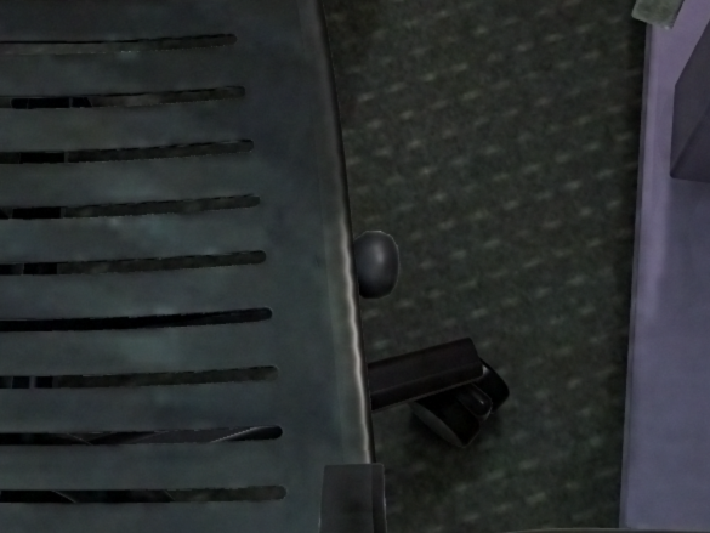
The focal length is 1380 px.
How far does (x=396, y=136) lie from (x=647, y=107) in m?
0.205

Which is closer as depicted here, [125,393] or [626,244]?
[125,393]

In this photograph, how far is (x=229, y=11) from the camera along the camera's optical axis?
2.078ft

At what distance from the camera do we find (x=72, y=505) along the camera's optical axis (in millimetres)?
600

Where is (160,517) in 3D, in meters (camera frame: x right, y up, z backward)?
(-0.084, -0.108, -0.588)

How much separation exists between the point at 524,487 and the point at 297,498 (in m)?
0.495

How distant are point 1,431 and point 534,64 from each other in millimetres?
656

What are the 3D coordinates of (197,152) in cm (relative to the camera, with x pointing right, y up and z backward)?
(-12.8, 9.2, -112.3)

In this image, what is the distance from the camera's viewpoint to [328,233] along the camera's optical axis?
0.592m

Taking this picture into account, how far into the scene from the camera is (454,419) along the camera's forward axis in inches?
39.20

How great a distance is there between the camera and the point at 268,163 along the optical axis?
61.1 centimetres

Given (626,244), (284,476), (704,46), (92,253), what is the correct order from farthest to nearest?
(626,244) → (704,46) → (92,253) → (284,476)

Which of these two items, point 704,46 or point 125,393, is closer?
point 125,393

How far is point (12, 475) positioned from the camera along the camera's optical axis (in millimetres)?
608

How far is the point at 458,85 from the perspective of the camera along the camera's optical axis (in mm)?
1139

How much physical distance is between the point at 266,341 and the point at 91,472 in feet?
0.321

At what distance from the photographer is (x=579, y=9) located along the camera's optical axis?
3.803ft

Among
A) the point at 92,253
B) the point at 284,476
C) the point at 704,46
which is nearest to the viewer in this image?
the point at 284,476

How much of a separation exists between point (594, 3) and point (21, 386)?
573 millimetres

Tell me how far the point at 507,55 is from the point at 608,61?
0.082 meters

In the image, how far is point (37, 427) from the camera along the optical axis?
2.008ft

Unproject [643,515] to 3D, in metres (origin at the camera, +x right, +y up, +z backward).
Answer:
(0.198, -0.171, -0.943)

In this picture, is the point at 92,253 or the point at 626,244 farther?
the point at 626,244
